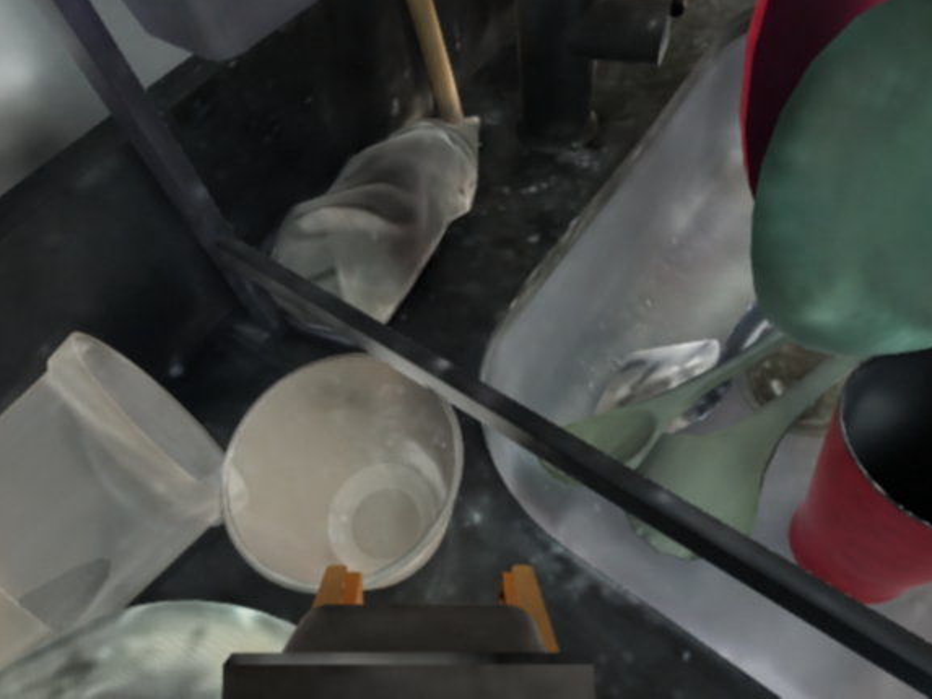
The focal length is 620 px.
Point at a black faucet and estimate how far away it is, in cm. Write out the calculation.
Pixel: (557, 57)
Edges: (517, 36), (670, 32)
Size in the image = √((670 - 517)² + (36 - 32)²) = 153 px
Physical size ≈ 7.5 cm
Distance = focal length × physical size / size in the image = 620 × 7.5 / 153 = 30.4 cm
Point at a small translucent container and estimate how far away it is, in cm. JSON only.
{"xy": [321, 451], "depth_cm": 24.6}
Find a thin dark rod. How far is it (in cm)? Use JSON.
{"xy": [680, 4], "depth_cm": 29.5}
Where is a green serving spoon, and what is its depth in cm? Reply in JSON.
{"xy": [607, 433], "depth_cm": 36.6}
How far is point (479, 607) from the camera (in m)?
0.06
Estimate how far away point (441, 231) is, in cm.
32.1
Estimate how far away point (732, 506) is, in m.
0.33
